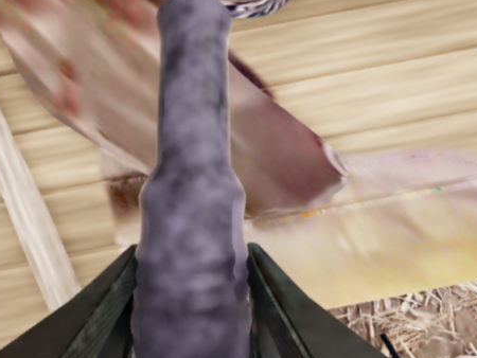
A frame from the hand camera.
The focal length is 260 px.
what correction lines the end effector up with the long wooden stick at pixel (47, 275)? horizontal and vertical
Move the gripper 89 mm to the left and 55 mm down.

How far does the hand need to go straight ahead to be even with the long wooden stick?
The long wooden stick is 44 mm ahead.

